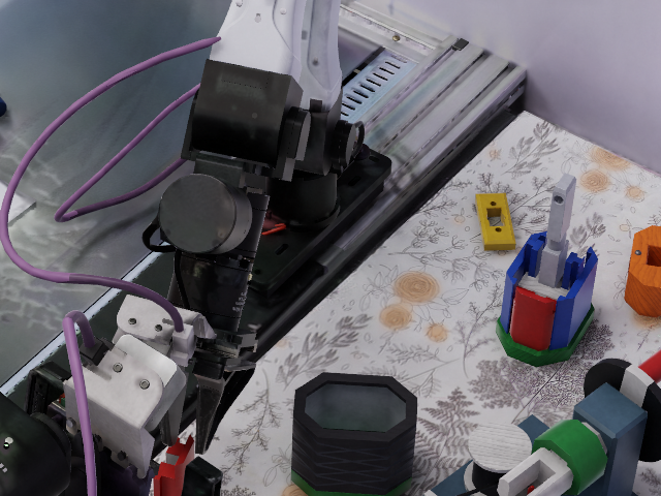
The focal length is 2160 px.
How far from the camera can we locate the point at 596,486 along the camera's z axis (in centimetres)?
166.1

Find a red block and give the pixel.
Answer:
(538,311)

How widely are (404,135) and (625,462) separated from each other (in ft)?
1.633

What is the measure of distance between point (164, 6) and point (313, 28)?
1.411ft

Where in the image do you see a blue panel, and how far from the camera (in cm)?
[575,277], 180.1 cm

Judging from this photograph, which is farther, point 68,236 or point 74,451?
point 68,236

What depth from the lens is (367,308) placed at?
186.9 cm

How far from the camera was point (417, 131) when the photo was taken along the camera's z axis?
203.6cm

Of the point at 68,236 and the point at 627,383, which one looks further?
the point at 68,236

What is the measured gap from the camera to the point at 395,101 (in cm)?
207.5

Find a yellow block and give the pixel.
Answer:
(492,200)

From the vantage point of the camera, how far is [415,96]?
207.2 centimetres

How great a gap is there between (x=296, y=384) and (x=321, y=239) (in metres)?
0.157

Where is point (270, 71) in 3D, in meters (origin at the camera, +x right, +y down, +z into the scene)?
(-0.046, -0.134, 1.650)

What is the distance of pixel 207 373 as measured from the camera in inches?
61.91

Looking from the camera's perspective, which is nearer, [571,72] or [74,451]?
[74,451]

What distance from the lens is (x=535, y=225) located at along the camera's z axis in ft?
6.399

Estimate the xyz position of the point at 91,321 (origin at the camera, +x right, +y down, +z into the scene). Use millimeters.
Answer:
(-203, 63, 1841)

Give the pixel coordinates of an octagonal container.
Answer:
[372,417]

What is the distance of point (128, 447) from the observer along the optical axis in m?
1.259

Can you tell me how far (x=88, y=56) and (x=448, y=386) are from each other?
0.533m
